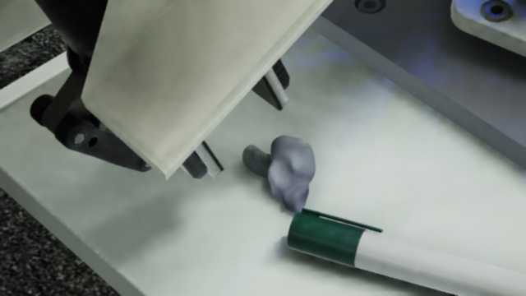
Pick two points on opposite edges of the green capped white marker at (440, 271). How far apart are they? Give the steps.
Real size ≈ 1.7 cm
Endpoints: (436, 289), (446, 253)
Apparent size = √((446 − 436)² + (289 − 253)²) = 37 px
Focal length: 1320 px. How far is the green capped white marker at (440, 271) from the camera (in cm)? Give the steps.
Distance from the camera = focal length × real size ÷ apparent size = 1320 × 1.7 ÷ 37 = 60.6 cm
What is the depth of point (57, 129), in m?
0.518
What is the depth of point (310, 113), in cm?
68.6
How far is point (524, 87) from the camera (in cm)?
66.6
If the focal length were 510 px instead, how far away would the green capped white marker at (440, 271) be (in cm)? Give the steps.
Distance from the camera = focal length × real size ÷ apparent size = 510 × 1.7 ÷ 37 = 23.4 cm
